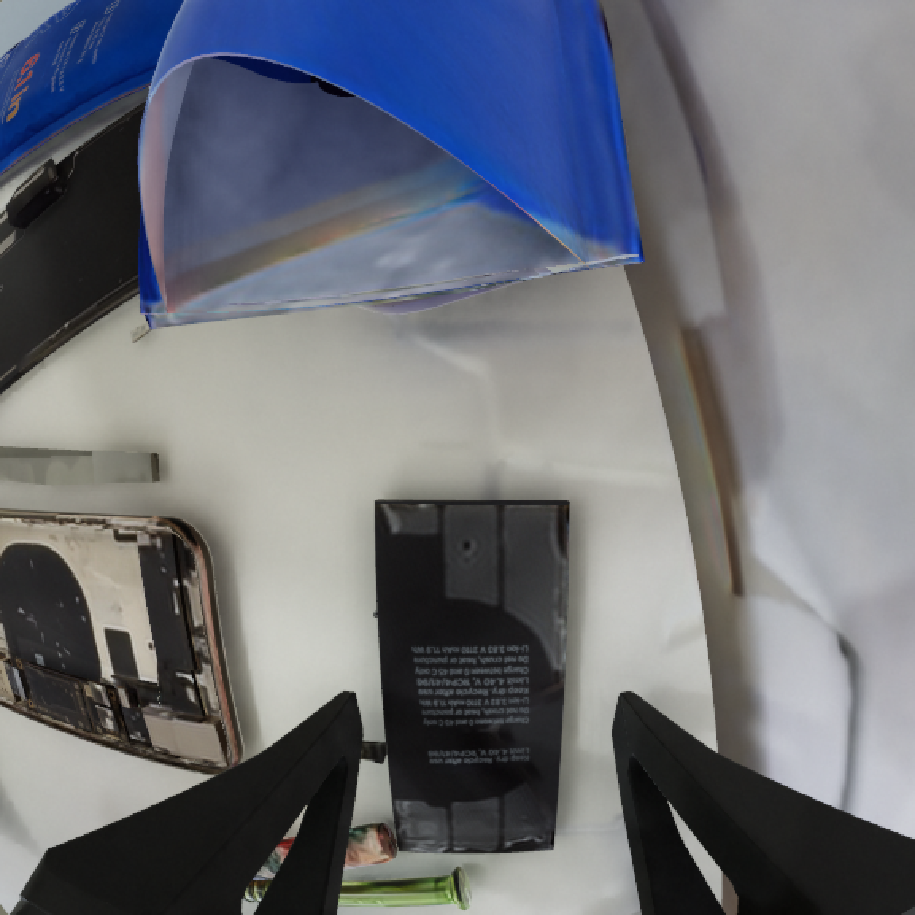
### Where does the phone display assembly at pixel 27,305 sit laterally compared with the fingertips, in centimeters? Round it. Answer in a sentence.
To line the gripper up with the phone display assembly at pixel 27,305, it needs to move 15 centimeters left.

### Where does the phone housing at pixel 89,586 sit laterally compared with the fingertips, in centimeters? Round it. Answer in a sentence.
To line the gripper up with the phone housing at pixel 89,586, it needs to move 12 centimeters left.

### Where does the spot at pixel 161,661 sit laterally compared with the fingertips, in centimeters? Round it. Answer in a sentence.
To line the gripper up with the spot at pixel 161,661, it needs to move 9 centimeters left.

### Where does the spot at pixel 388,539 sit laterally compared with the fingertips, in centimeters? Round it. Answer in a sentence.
To line the gripper up with the spot at pixel 388,539, it needs to move 2 centimeters left.

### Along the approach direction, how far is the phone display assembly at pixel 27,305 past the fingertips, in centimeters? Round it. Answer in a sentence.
Moving straight along its axis, the tool tip reaches the level of the phone display assembly at pixel 27,305 after 4 centimeters.

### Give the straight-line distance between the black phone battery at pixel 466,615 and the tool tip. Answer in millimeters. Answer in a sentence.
Right now, the black phone battery at pixel 466,615 is 24 millimeters from the gripper tips.

